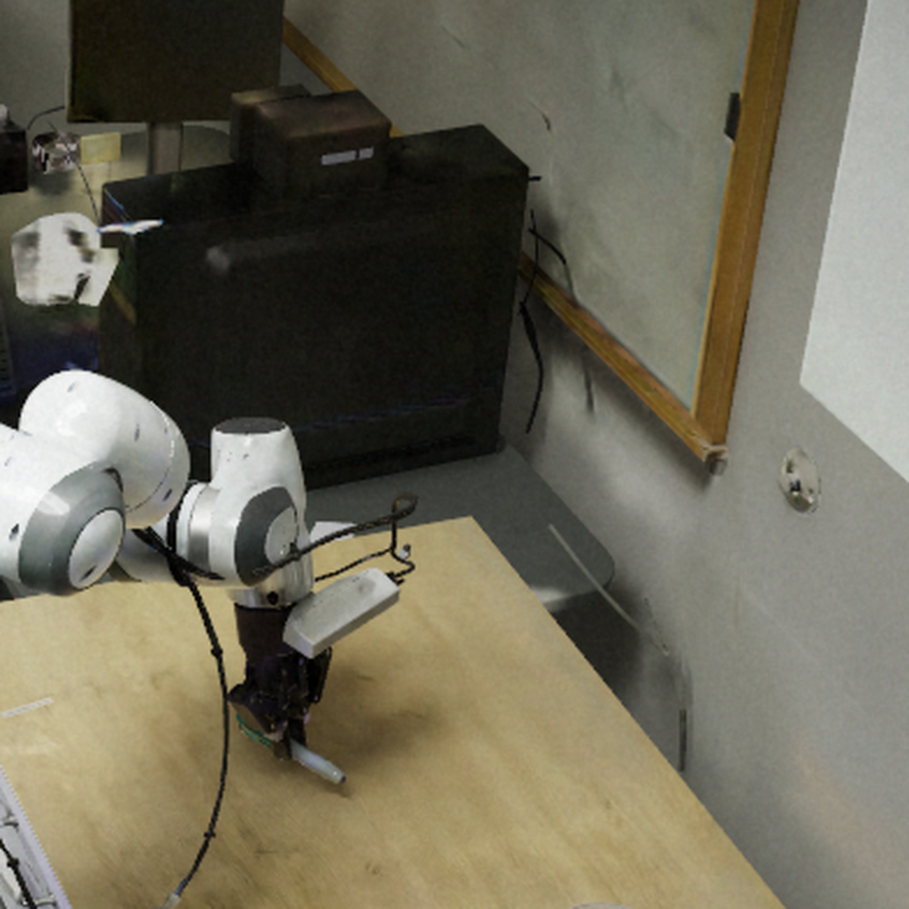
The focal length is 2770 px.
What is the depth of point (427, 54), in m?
3.78
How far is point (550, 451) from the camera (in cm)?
370.7
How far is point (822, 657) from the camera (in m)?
3.18
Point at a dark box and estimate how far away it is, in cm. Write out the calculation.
Position in the image: (288, 147)
Edge pixels: (252, 154), (389, 134)
Size in the image = sqrt((389 - 252)^2 + (154 - 134)^2) = 138 px
Real size ≈ 16.7 cm
Depth = focal length * real size / size in the image = 2770 * 16.7 / 138 = 335.2 cm
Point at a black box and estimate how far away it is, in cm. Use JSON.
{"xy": [5, 161], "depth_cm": 412.4}
